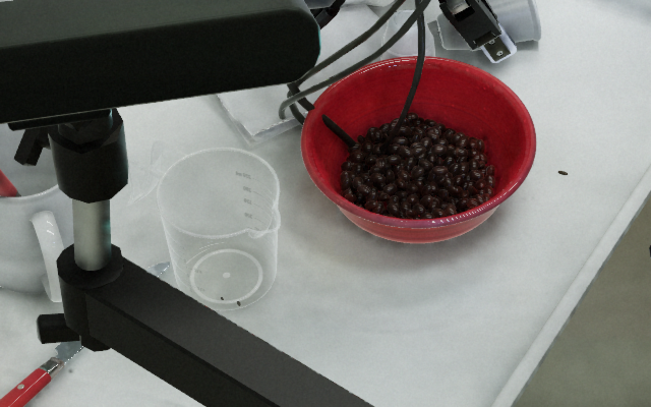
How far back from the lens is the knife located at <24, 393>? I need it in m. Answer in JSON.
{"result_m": 1.60}
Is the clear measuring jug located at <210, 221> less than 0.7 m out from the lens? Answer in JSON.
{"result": false}
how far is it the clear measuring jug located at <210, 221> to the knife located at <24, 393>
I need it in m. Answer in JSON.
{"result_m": 0.18}
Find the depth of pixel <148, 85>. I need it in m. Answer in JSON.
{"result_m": 0.79}
